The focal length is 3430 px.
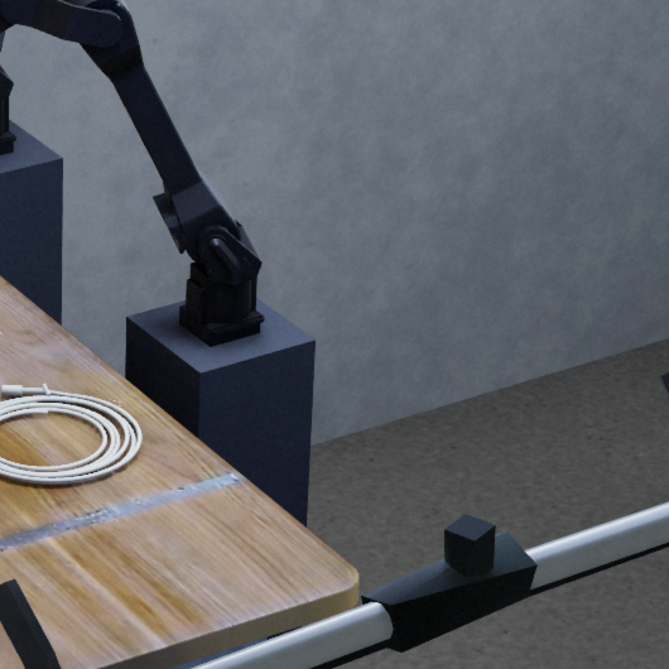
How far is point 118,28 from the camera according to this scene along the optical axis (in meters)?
3.274

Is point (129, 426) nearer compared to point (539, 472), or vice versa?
point (129, 426)

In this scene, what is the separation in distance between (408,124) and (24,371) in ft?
5.236

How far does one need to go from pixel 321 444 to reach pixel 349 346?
0.508 feet

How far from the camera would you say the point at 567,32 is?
501.5cm

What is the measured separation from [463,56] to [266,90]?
340mm

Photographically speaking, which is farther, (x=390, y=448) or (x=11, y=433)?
(x=390, y=448)

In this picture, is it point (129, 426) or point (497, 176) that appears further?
point (497, 176)

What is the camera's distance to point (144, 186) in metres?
4.676

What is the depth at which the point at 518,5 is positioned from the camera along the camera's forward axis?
4.939 metres

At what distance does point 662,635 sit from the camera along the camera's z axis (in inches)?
182.37

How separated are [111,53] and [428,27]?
161.2 centimetres

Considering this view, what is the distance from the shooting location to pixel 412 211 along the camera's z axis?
4976 millimetres

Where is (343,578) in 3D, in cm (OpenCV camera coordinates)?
(0.9, 22.0, 309.0)

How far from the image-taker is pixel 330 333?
4977mm

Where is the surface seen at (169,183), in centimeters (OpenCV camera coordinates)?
(-16.3, -14.9, 339.2)

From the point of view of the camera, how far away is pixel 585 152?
201.96 inches

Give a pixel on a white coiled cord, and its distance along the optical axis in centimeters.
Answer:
[112, 455], 325.6 centimeters
